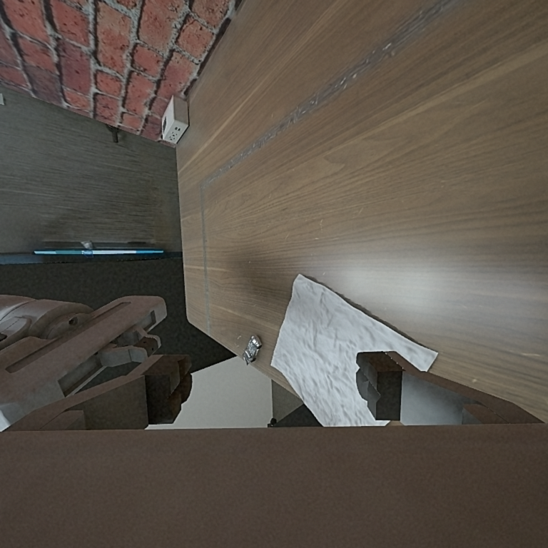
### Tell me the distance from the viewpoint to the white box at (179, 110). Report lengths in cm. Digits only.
62.6

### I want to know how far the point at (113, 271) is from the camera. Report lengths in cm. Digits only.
150.9

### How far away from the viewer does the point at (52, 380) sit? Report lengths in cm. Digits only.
19.3

